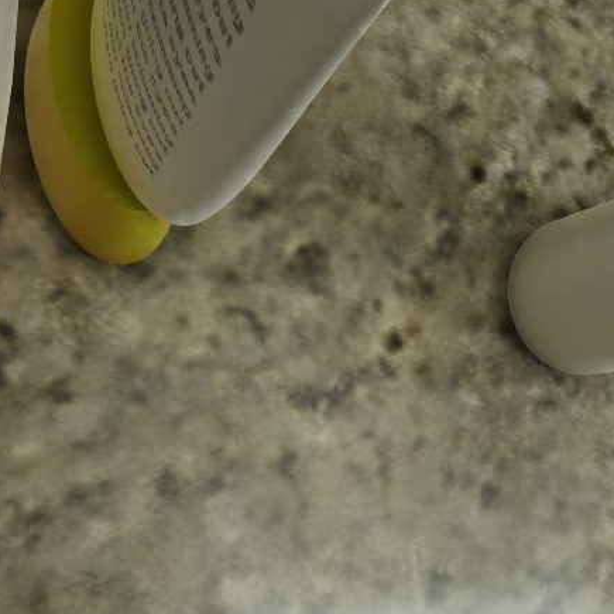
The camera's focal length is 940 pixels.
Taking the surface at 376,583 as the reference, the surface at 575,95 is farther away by 3 centimeters.
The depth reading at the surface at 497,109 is 22 centimeters.
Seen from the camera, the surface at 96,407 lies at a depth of 18 centimeters.
